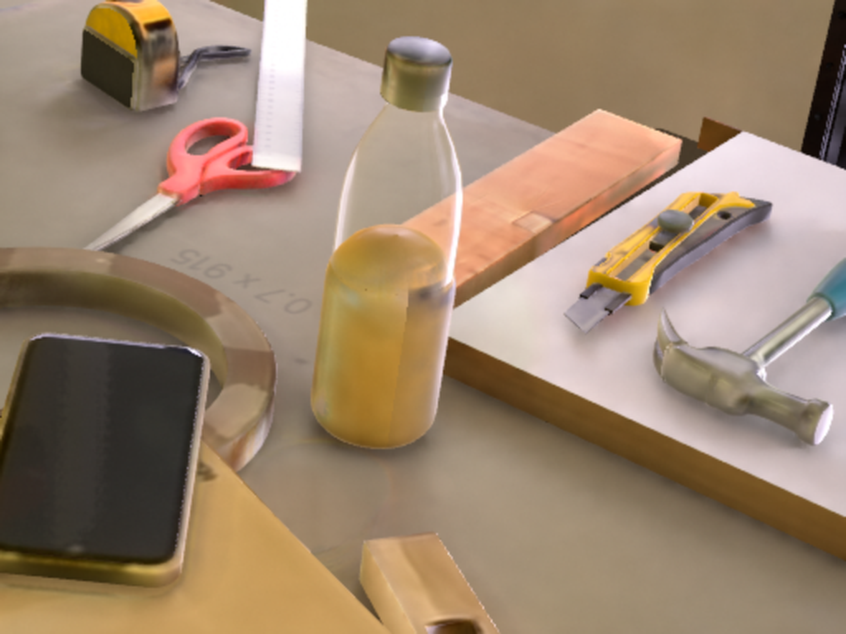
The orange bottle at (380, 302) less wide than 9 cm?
yes

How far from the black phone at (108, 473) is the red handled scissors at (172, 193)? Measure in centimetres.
~38.4 cm

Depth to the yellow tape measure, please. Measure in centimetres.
~135.0 cm

